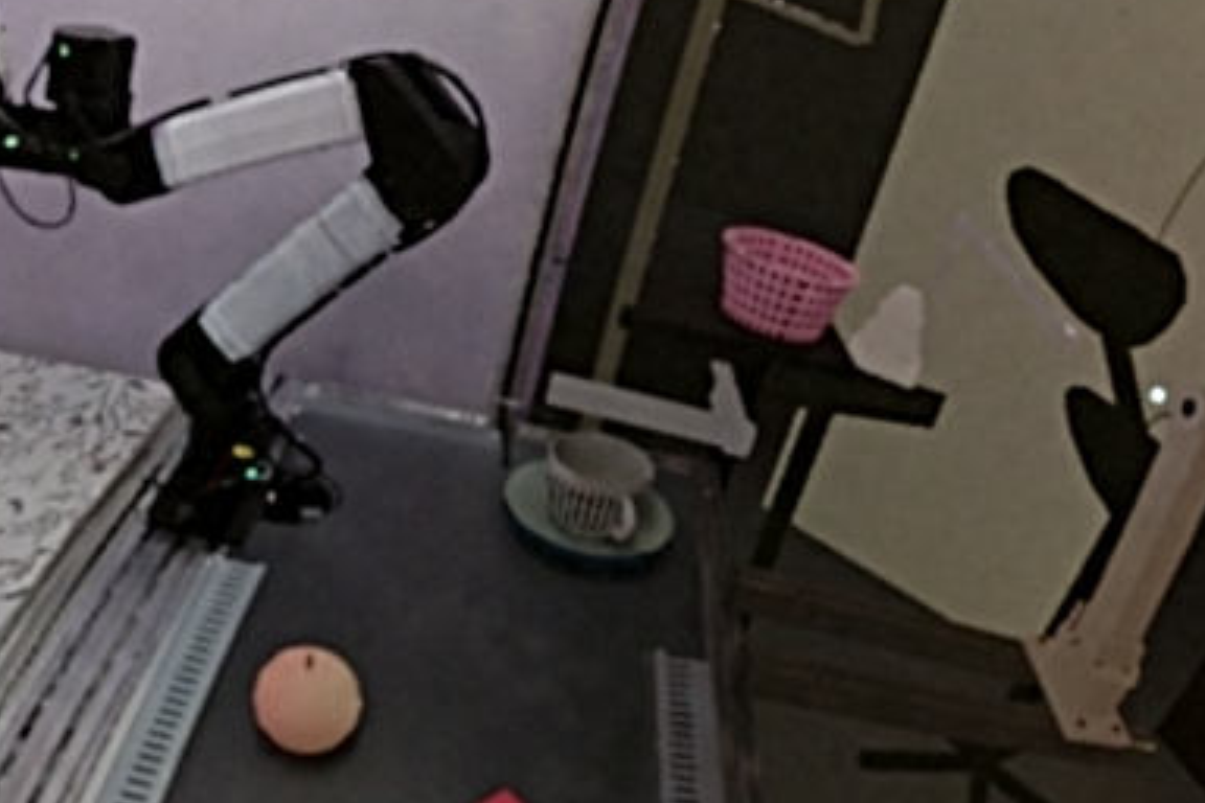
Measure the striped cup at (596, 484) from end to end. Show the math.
Real size ≈ 8.7 cm
Edges: (546, 476), (645, 492)
Size in pixels = √((645 - 546)² + (492 - 476)²) = 100 px
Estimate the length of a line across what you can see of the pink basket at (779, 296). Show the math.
Real size ≈ 15.0 cm
Edges: (725, 268), (840, 306)
Size in pixels = √((840 - 725)² + (306 - 268)²) = 121 px
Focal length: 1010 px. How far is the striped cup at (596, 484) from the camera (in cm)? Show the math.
Depth = focal length · real size / size in pixels = 1010 · 8.7 / 100 = 87.9 cm
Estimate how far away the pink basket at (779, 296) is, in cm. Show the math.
Depth = focal length · real size / size in pixels = 1010 · 15.0 / 121 = 125.2 cm
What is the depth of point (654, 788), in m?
0.689
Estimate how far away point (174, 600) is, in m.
0.699
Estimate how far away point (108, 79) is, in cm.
62.7
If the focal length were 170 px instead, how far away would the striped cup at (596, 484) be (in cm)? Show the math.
Depth = focal length · real size / size in pixels = 170 · 8.7 / 100 = 14.8 cm
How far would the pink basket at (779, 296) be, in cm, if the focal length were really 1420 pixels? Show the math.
Depth = focal length · real size / size in pixels = 1420 · 15.0 / 121 = 176.0 cm
